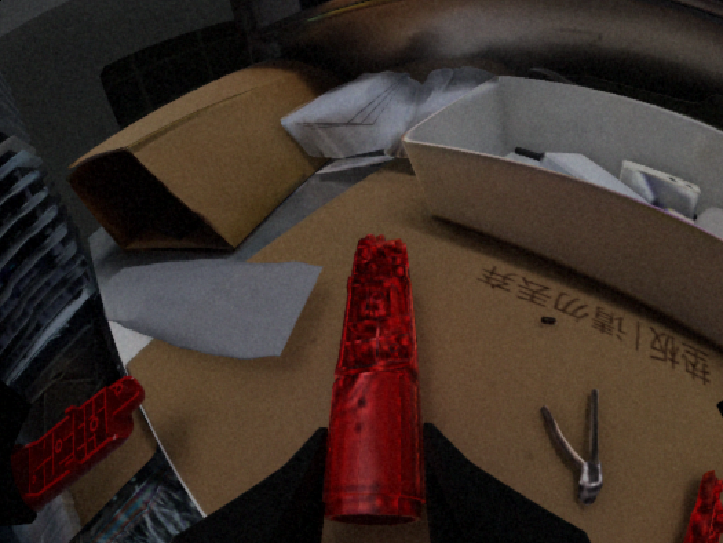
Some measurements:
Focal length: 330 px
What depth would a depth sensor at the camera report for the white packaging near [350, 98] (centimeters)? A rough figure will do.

40

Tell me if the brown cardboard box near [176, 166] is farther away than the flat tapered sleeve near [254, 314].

yep

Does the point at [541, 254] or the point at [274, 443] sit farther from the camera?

point at [541, 254]

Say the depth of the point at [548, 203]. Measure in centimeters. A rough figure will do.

18

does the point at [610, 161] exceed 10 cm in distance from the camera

yep

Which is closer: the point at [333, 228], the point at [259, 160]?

point at [333, 228]

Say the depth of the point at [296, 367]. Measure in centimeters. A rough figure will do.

19

